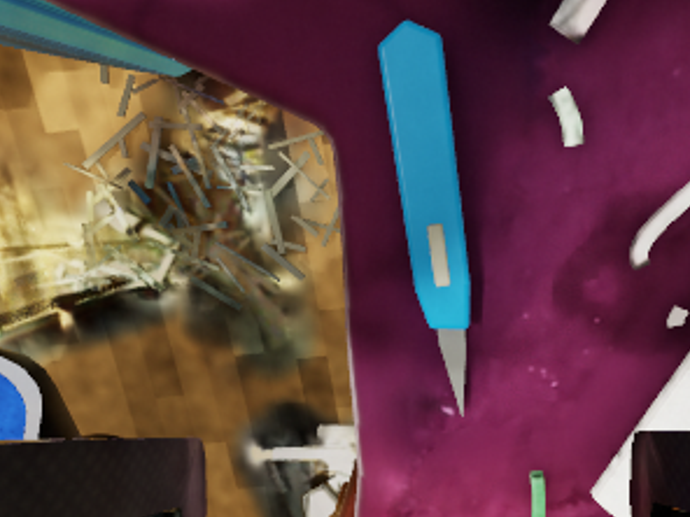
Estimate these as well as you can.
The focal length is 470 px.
From the lens, the spot at pixel (192, 131) is about seventy-two centimetres away.
The z-distance from the camera to the blue utility knife located at (432, 210) is twenty centimetres.
Measured from the camera, the spot at pixel (117, 250) is seventy-nine centimetres away.
The distance from the camera to the spot at pixel (120, 215) is seventy-eight centimetres.
The depth at the spot at pixel (5, 1) is twenty-six centimetres.
The blue utility knife located at (432, 210) and the spot at pixel (120, 215) are sixty-eight centimetres apart.
